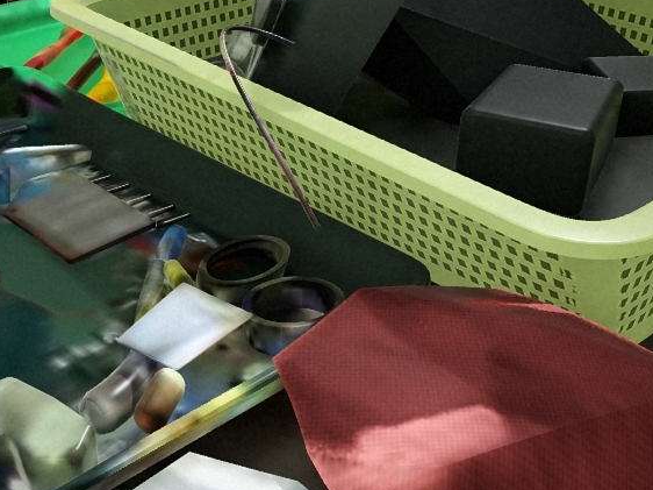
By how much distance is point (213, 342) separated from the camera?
0.357 meters

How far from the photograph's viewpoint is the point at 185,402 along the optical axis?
0.363 m

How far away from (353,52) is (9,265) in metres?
0.192

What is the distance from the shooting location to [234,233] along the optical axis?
47.4 centimetres

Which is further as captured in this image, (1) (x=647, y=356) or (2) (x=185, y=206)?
(2) (x=185, y=206)

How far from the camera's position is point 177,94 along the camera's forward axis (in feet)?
1.624

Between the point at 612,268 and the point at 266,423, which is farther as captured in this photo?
the point at 266,423

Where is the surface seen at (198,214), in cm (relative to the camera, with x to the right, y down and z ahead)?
(-6.7, -1.6, 49.0)

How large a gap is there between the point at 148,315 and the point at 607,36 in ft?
1.062

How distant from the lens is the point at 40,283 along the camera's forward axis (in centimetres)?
43.1

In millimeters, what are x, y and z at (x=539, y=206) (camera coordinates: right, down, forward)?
(96, -17, 422)

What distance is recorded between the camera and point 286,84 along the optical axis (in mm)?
472

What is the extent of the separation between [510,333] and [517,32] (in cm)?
23.8

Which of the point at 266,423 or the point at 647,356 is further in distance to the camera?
the point at 266,423

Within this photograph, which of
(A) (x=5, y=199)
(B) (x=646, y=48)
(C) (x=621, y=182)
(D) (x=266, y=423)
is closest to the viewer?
(D) (x=266, y=423)

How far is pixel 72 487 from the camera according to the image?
28.9 cm

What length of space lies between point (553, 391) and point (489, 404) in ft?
0.079

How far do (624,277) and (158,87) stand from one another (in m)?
0.273

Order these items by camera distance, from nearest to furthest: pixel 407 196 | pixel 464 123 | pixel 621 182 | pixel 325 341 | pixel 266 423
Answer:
pixel 325 341, pixel 266 423, pixel 407 196, pixel 464 123, pixel 621 182

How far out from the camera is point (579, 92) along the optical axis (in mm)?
448

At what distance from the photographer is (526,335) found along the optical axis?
33.0 centimetres

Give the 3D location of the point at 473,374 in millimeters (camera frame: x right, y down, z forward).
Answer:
(49, 43, 312)

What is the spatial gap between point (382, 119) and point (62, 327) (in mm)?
219
